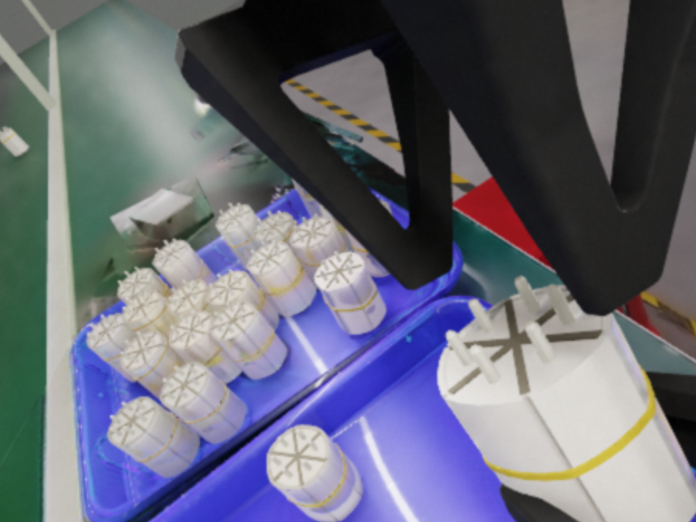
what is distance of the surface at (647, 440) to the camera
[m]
0.090 m
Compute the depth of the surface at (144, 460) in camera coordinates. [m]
0.314 m
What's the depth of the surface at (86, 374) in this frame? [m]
0.442 m
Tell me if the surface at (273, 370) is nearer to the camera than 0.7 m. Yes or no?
yes
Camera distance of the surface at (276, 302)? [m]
0.411 m
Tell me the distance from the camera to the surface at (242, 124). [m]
0.119 m
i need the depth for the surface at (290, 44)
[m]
0.116 m
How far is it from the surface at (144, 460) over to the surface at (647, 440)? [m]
0.322 m
